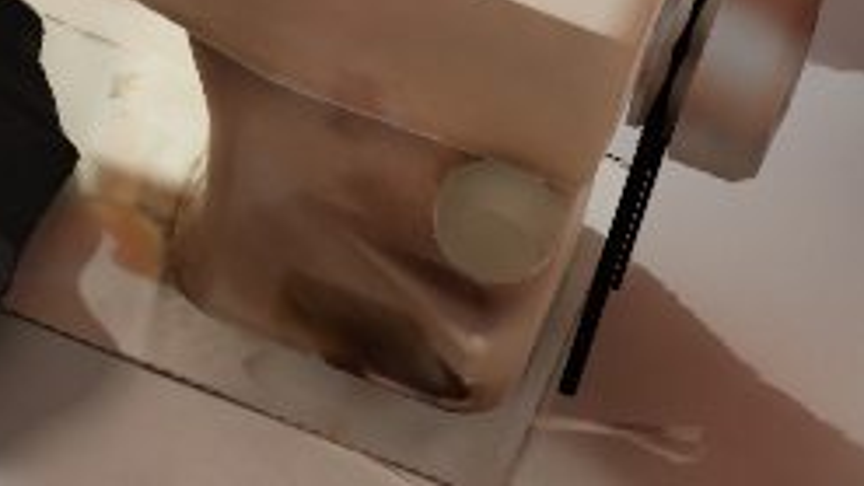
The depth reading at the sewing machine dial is 2.26 m.
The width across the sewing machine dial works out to 0.05 m.
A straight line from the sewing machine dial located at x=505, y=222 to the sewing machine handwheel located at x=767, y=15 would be 0.12 m long.
